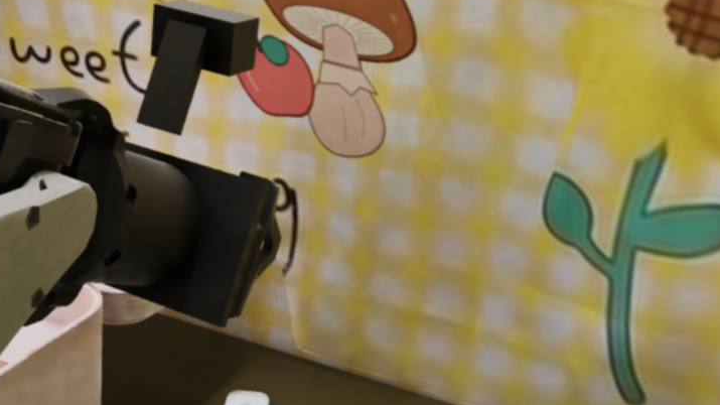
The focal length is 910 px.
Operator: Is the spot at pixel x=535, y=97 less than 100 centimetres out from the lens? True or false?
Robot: True.
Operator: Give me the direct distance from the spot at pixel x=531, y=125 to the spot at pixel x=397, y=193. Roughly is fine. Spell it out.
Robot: Ten centimetres.
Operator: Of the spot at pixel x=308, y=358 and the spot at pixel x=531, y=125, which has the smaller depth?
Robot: The spot at pixel x=531, y=125.
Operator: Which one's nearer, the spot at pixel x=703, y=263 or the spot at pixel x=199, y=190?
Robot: The spot at pixel x=199, y=190.
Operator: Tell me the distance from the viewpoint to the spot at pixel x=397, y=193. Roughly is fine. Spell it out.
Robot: Sixty-one centimetres.
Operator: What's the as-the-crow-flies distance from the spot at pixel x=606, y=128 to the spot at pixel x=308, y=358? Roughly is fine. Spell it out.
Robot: Thirty centimetres.
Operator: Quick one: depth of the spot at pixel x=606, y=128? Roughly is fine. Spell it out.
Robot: Fifty-five centimetres.
